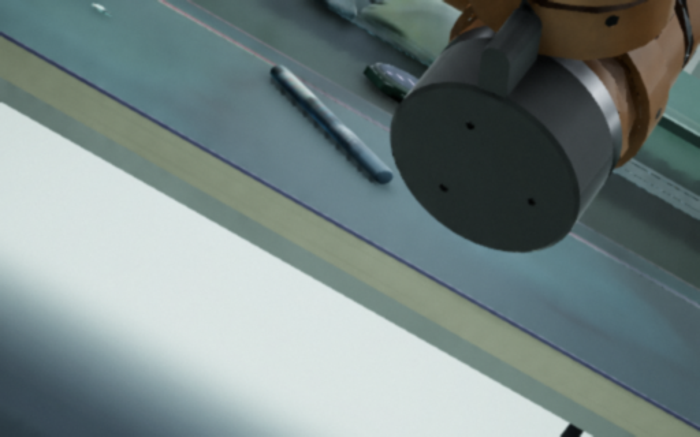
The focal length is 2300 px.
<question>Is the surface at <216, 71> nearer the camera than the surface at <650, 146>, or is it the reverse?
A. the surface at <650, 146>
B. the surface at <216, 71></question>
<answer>B. the surface at <216, 71></answer>
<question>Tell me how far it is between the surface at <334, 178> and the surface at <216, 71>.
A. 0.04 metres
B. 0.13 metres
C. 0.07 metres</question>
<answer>B. 0.13 metres</answer>
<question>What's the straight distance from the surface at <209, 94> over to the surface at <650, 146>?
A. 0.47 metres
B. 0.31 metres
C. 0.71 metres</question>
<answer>C. 0.71 metres</answer>
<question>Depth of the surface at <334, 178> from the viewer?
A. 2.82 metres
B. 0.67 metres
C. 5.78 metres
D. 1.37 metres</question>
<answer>D. 1.37 metres</answer>
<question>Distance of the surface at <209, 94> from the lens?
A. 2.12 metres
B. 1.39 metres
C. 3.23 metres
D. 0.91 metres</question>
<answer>B. 1.39 metres</answer>
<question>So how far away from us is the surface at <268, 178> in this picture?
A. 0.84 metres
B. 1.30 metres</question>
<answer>B. 1.30 metres</answer>
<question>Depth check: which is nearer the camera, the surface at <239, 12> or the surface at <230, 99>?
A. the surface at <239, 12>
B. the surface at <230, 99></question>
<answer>B. the surface at <230, 99></answer>
